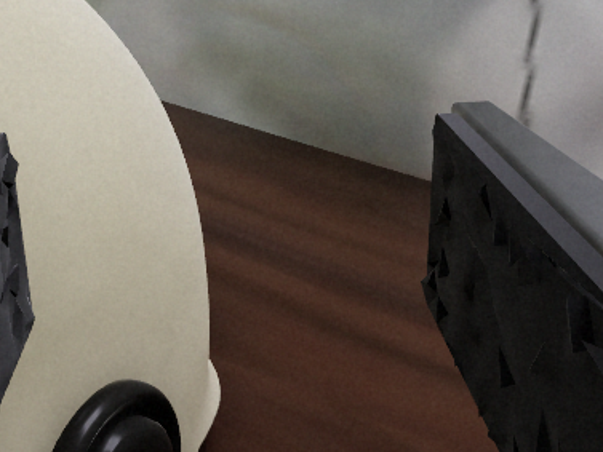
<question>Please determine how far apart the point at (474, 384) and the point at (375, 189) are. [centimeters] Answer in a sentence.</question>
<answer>A string stretched from the point at (474, 384) to the point at (375, 189) would measure 39 centimeters.</answer>
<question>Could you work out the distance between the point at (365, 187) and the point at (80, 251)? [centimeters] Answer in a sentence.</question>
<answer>Taking depth into account, the point at (365, 187) and the point at (80, 251) are 32 centimeters apart.</answer>
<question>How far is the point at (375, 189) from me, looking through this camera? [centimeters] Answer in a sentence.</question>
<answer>The distance between the camera and the point at (375, 189) comes out to 47 centimeters.</answer>
